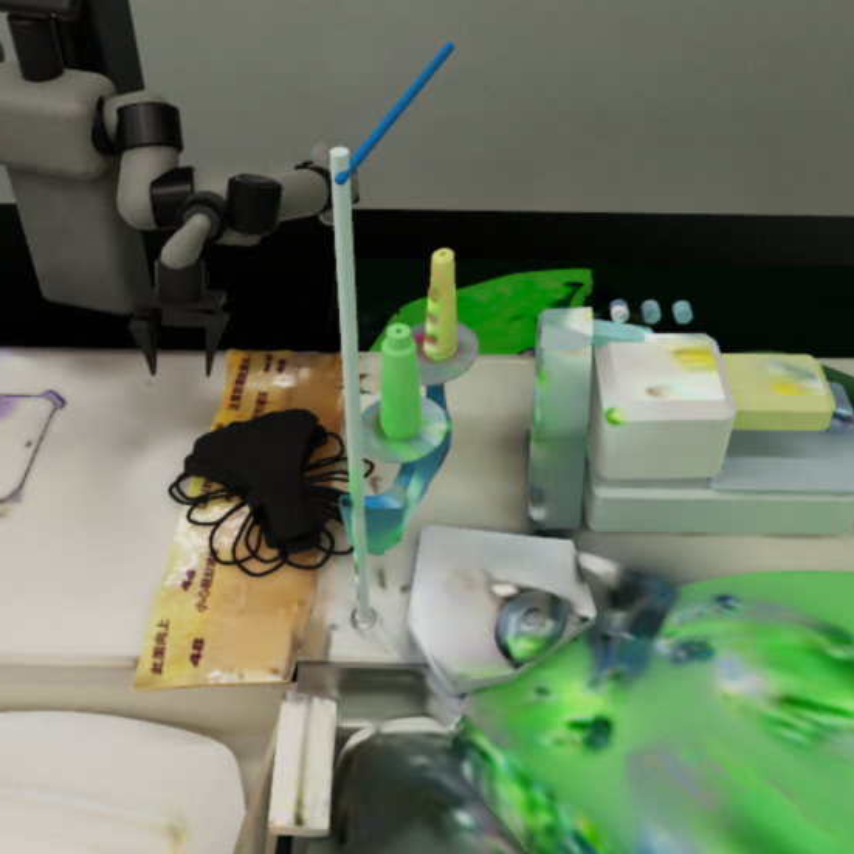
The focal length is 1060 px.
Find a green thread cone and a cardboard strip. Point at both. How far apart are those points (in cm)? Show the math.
Green thread cone: at (400, 406), depth ≈ 113.9 cm
Cardboard strip: at (223, 603), depth ≈ 123.7 cm
Gap in the image plane ≈ 31.7 cm
Depth gap = 123.7 - 113.9 = 9.8 cm
Distance = √(gap in the image plane² + depth gap²) = √(31.7² + 9.8²) = 33.2 cm
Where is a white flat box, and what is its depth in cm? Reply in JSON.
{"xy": [456, 619], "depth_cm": 120.4}
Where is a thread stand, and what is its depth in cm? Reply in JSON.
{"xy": [420, 465], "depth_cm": 119.5}
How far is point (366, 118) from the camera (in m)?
3.019
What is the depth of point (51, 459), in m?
1.418
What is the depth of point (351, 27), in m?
2.844
